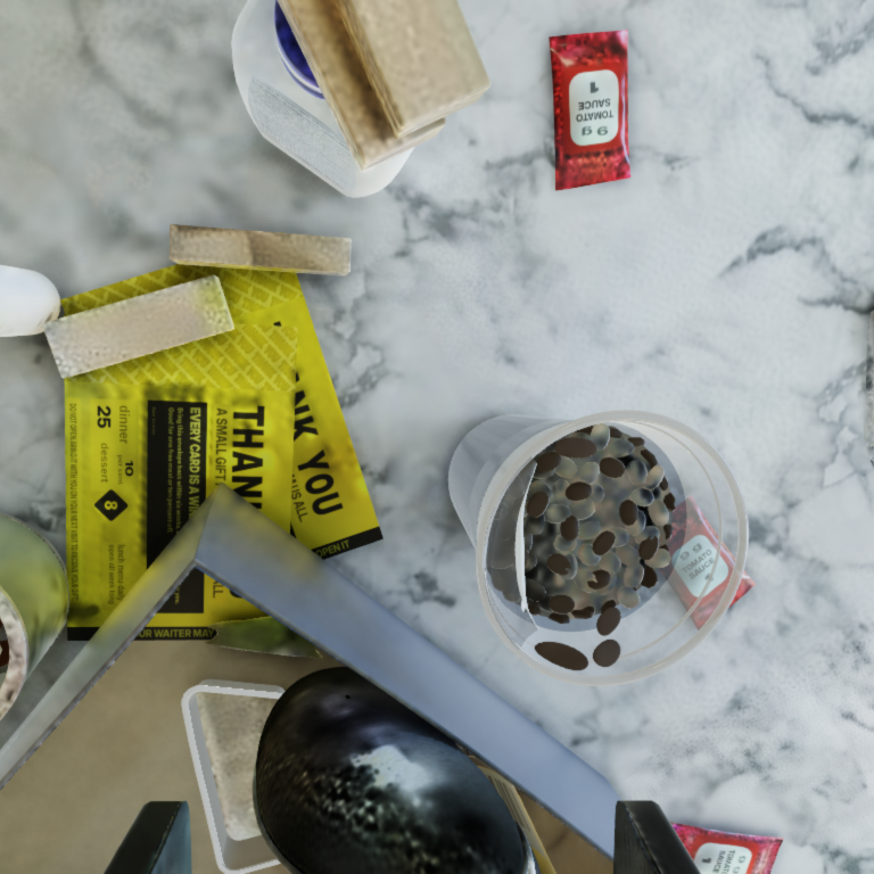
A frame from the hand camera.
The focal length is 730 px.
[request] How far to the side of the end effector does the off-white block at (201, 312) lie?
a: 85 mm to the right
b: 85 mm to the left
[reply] b
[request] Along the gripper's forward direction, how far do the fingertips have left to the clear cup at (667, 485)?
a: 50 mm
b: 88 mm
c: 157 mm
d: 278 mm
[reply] c
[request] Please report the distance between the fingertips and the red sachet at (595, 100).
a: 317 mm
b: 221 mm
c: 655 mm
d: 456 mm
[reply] a
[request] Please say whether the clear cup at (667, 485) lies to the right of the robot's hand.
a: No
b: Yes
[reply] b
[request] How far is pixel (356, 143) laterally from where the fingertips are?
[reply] 11 mm to the left.
